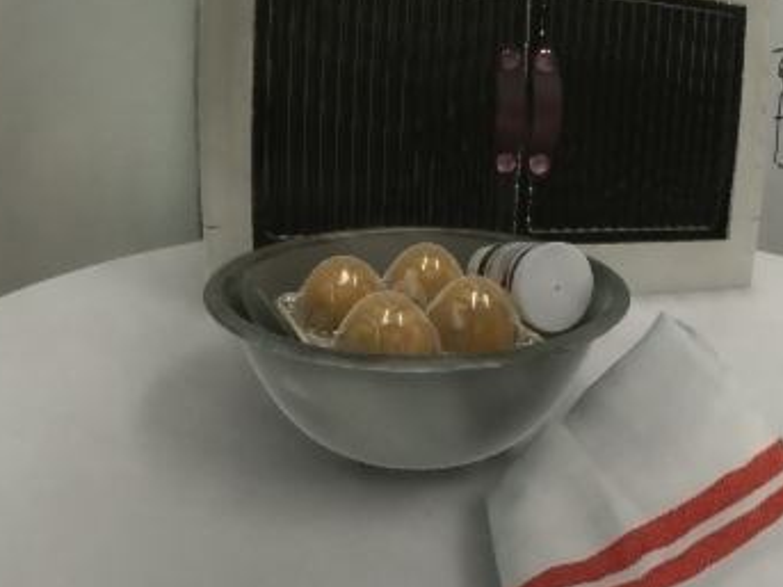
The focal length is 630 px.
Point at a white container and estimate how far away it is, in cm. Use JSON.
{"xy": [533, 284], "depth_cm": 29.5}
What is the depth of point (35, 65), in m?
0.620
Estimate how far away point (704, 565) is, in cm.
17.7
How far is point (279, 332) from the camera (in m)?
0.235
